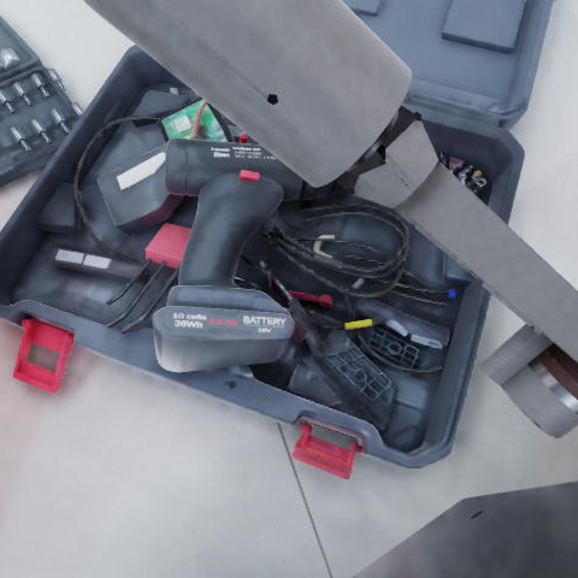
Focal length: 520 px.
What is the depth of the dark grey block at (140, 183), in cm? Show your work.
True size ≈ 6.3 cm
Opposite edges: (131, 161), (157, 223)
Size in the image = √((157 - 131)² + (223 - 161)²) = 67 px
Distance = focal length · true size / size in the image = 520 · 6.3 / 67 = 48.9 cm
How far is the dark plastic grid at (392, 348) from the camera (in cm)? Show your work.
True size ≈ 4.8 cm
Opposite edges: (365, 333), (415, 361)
Size in the image = √((415 - 365)² + (361 - 333)²) = 57 px
Distance = focal length · true size / size in the image = 520 · 4.8 / 57 = 43.8 cm
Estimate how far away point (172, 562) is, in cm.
38.9
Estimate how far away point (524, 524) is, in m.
0.119
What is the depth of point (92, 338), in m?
0.413
